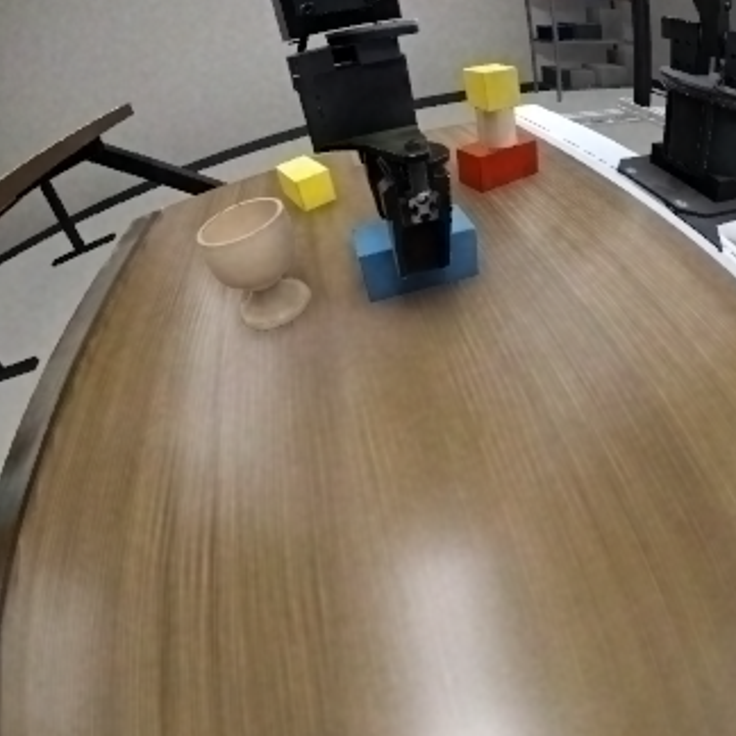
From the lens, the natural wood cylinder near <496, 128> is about 24.4 cm away.
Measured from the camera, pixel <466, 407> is 15.9 cm away.
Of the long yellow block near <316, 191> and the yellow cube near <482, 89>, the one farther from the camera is the long yellow block.
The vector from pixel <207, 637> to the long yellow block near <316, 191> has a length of 29.8 cm.
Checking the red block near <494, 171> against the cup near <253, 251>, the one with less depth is the cup.
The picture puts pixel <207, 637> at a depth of 11.4 cm.
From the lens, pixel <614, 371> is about 15.2 cm away.
